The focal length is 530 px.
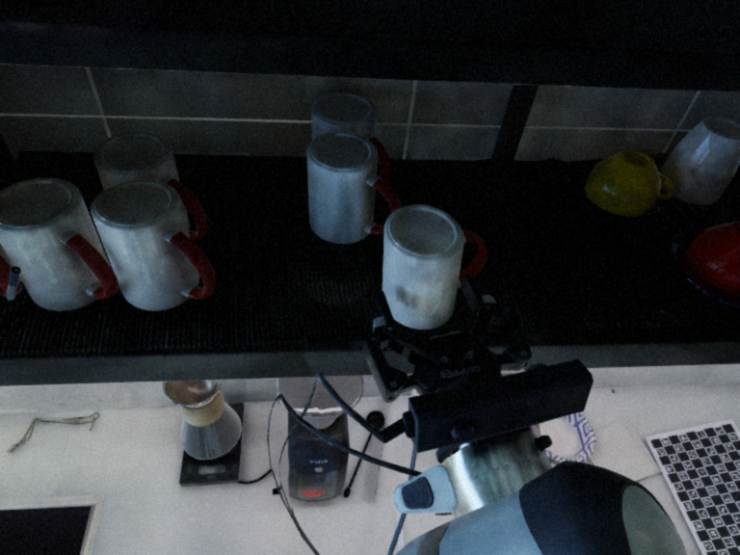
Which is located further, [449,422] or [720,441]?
[720,441]

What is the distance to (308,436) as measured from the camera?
36.92 inches

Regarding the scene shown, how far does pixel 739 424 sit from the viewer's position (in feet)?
4.196

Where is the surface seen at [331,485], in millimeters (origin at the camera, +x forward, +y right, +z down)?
(1008, -73, 396)

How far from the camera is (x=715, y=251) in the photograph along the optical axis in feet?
2.014

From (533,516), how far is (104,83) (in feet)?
2.203

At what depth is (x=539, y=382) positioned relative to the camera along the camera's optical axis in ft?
1.216

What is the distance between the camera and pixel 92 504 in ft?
3.421

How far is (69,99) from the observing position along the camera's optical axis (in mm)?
668

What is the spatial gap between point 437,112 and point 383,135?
0.081 m

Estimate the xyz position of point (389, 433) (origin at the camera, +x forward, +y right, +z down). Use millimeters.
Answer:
(361, 13, 106)

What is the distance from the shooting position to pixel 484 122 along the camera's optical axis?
0.747 meters

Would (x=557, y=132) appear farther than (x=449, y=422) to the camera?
Yes

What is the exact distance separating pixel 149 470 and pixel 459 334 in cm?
88.2

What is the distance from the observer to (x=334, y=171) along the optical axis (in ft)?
1.851

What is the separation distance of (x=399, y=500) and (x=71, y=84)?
0.617m

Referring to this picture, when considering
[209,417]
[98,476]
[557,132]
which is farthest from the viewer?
[98,476]
